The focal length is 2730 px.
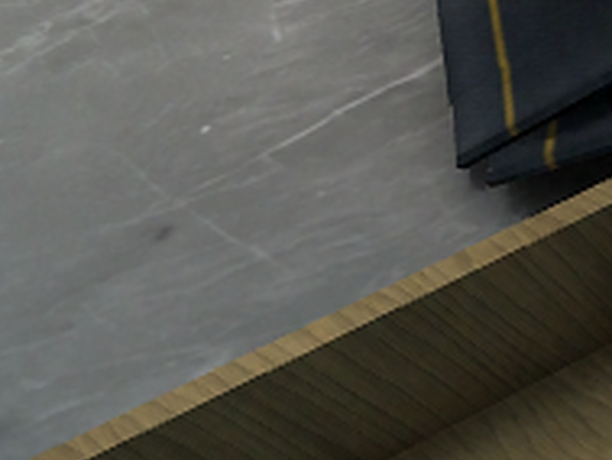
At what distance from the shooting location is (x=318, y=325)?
0.548m

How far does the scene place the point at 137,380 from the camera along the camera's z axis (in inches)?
23.93

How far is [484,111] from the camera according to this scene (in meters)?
0.668

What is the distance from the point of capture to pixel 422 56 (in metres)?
0.716

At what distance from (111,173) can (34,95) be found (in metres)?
0.049

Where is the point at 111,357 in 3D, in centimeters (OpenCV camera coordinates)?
(-4.4, 2.9, 61.6)

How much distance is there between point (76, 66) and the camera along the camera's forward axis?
73.3cm

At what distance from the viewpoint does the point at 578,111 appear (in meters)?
0.657

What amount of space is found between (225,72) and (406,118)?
5.7cm

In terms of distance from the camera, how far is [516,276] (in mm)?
566

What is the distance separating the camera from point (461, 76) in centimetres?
68.9

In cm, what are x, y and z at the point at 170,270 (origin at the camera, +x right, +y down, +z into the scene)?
(-3.2, 0.9, 64.4)

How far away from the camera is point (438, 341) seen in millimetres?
560

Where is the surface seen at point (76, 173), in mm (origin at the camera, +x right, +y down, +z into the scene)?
(-57, -14, 686)
